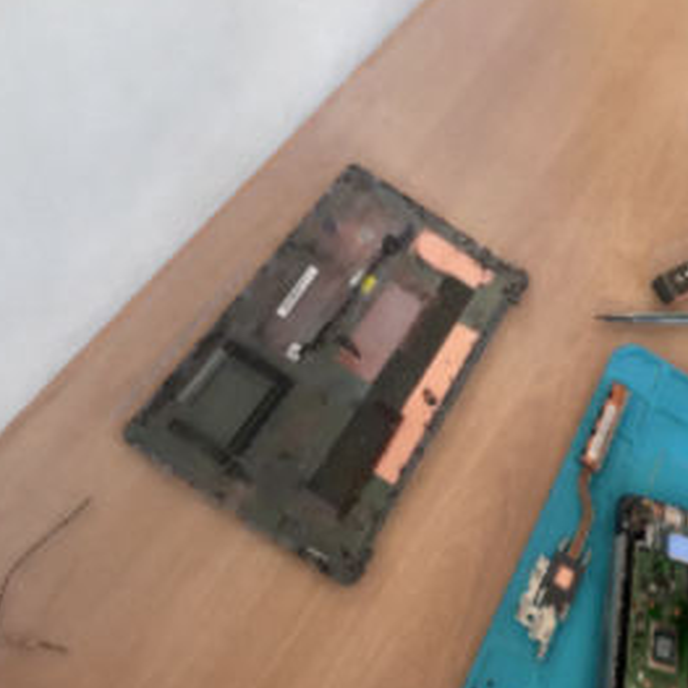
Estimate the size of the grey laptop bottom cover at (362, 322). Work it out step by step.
Actual size ≈ 36.0 cm
Edge pixels: (235, 513), (434, 214)
Size in pixels = √((434 − 235)² + (513 − 214)²) = 359 px
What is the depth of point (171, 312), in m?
0.461
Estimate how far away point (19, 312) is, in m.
0.344
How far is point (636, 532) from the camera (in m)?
0.450
